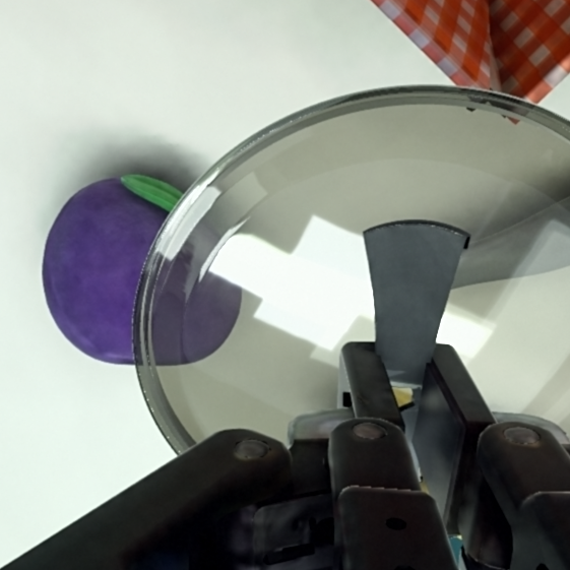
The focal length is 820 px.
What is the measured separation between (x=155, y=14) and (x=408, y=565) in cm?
27.0

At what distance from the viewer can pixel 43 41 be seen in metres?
0.320

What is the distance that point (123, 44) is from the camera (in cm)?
32.1

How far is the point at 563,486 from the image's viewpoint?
11.2 centimetres

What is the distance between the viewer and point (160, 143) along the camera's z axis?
0.340m

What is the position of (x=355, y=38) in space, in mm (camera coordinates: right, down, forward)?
(25, -92, 320)

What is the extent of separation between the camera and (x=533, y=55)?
0.775ft

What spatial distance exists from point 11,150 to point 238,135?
9.6 cm

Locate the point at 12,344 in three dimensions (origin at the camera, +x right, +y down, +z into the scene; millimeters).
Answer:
(-134, 29, 389)

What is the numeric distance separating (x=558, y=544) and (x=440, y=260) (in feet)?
0.233

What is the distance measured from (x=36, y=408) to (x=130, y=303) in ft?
0.453

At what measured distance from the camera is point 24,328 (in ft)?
1.261

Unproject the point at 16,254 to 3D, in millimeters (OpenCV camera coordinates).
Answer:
(-123, -14, 365)

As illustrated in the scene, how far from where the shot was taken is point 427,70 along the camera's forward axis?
326mm

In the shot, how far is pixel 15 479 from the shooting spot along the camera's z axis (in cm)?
43.2

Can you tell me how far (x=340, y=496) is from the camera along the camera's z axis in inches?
4.05
